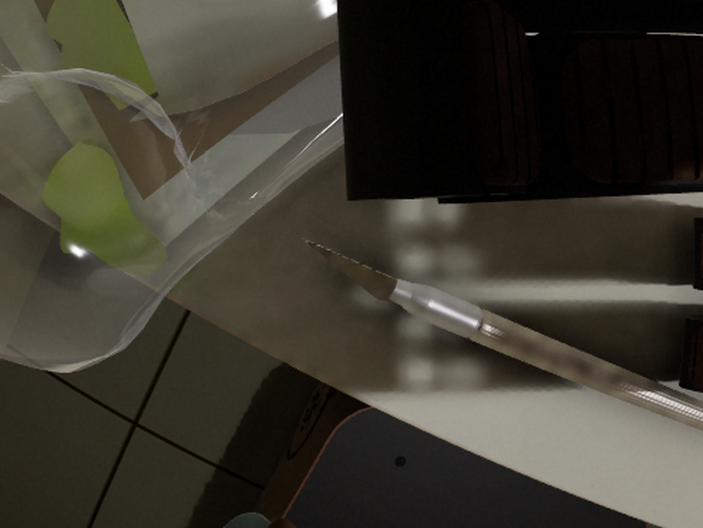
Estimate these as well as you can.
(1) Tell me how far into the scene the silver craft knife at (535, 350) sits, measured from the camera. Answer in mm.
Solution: 129 millimeters
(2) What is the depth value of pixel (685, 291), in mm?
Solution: 142 millimeters
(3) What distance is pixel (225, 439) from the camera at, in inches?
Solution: 33.7 inches
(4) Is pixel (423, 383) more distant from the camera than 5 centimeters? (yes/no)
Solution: yes
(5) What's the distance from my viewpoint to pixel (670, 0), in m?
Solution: 0.059 meters
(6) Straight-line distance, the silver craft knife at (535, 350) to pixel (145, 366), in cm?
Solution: 81.7 centimeters
